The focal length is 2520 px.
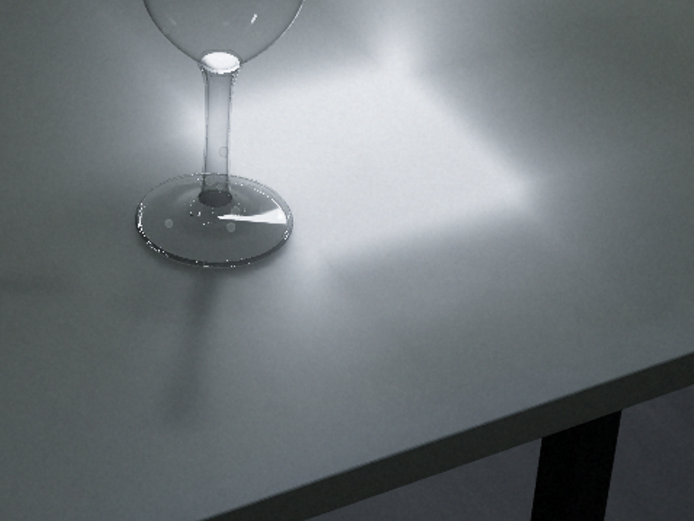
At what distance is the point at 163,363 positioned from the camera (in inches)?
32.61

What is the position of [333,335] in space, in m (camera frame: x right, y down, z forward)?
(-0.005, 0.025, 0.845)

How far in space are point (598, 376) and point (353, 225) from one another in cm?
11.4

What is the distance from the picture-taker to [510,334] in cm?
85.2

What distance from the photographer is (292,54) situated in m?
0.987

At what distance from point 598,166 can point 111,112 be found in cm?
18.4

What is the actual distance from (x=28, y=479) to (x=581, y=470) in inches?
11.00

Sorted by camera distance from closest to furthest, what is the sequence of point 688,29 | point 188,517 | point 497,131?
point 188,517
point 497,131
point 688,29

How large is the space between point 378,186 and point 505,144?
0.190 ft

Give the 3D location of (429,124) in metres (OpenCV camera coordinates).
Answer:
(0.031, -0.052, 0.953)

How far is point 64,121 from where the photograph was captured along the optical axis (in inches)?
36.98

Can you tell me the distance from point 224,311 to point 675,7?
281mm

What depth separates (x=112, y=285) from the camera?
33.88 inches

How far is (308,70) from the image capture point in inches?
38.51

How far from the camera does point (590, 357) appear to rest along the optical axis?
84.4 cm

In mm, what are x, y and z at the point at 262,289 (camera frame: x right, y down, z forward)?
(-29, 10, 864)

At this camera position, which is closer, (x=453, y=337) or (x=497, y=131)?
(x=453, y=337)

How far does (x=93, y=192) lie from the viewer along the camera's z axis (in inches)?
35.58

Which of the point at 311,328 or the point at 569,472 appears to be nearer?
the point at 311,328

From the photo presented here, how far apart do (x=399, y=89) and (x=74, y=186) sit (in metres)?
0.141

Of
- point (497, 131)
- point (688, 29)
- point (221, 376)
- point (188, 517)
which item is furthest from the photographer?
point (688, 29)

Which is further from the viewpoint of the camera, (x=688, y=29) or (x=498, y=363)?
(x=688, y=29)

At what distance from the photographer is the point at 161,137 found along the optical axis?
0.935 m
